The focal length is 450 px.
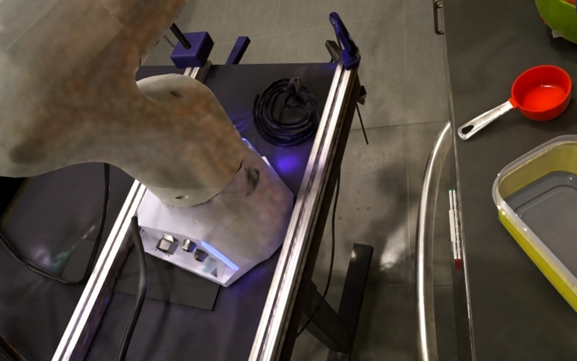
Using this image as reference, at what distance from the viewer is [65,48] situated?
0.28m

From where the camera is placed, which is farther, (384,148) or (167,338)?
(384,148)

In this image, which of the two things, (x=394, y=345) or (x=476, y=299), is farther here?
(x=394, y=345)

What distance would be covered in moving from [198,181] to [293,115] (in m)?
0.28

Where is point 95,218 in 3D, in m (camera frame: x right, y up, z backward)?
(-0.292, -0.058, -0.695)

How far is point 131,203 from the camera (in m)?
0.66

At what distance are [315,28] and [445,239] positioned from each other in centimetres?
117.4

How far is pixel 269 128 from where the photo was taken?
0.68 meters

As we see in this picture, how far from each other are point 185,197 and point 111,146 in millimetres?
119

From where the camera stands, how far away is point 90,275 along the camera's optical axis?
0.64m

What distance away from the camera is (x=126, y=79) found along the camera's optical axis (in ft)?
1.08

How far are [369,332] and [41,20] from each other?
4.034 feet

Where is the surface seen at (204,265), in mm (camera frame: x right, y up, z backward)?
(-106, -109, -581)

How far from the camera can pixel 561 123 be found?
0.54m

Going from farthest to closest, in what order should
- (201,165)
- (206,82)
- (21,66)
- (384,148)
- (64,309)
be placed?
(384,148), (206,82), (64,309), (201,165), (21,66)

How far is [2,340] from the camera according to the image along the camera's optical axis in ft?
1.79

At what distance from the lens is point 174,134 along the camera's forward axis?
0.38 metres
